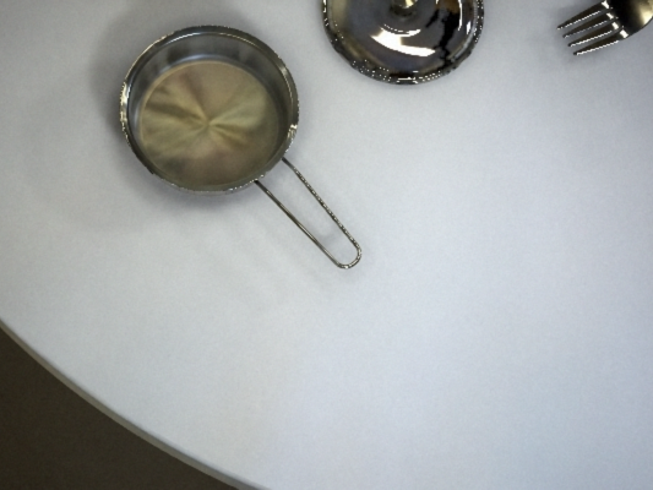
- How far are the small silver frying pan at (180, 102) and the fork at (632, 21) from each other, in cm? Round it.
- 27 centimetres.
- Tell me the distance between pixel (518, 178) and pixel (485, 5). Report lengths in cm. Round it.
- 11 centimetres.
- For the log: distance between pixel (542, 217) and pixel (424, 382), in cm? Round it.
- 12 centimetres.
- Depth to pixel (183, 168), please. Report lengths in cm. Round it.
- 106 centimetres.
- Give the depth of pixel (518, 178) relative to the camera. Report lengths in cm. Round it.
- 107 centimetres.
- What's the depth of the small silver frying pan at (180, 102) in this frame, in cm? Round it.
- 107 centimetres.
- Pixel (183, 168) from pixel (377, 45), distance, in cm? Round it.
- 13 centimetres.
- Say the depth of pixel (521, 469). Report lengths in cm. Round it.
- 102 centimetres.
